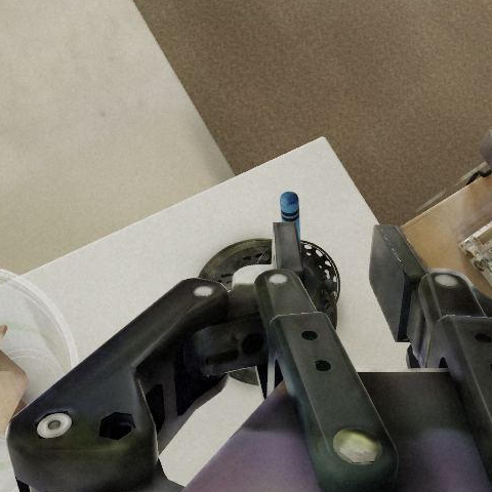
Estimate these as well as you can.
> fingers to pixel [100, 304] how far
I need it in centimeters.
18.5
> Which way should the end effector shift to line up with pixel [105, 186], left or right?
left
> How far must the end effector move forward until its tips are level with pixel [168, 205] (centimeters)?
37.4
